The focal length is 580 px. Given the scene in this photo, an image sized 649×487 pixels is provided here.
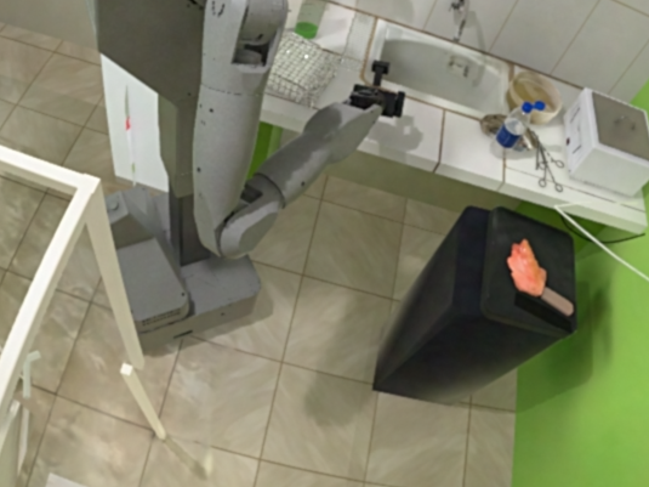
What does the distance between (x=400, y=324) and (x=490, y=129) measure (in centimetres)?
74.0

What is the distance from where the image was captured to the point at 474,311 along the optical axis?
1.473m

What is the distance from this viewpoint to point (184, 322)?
1966 millimetres

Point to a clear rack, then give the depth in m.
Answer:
[302,57], 1.595 m

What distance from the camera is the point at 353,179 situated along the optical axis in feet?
8.666

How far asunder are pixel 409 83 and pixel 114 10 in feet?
4.271

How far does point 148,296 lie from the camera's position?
1.811 metres

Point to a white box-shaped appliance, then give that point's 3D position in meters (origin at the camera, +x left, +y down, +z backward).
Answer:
[593, 157], at (-0.790, -0.241, -1.575)

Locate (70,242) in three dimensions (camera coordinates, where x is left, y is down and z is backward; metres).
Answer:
(0.285, 0.005, -0.618)

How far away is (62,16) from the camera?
2573 mm

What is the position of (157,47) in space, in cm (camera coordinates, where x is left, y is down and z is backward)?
(33.7, -37.3, -107.5)

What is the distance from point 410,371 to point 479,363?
26.3 cm

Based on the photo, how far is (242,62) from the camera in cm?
93.6

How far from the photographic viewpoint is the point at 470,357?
1.721 metres

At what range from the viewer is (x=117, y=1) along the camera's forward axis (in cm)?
93.1

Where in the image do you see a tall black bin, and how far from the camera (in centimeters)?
(444, 360), 177.7 centimeters
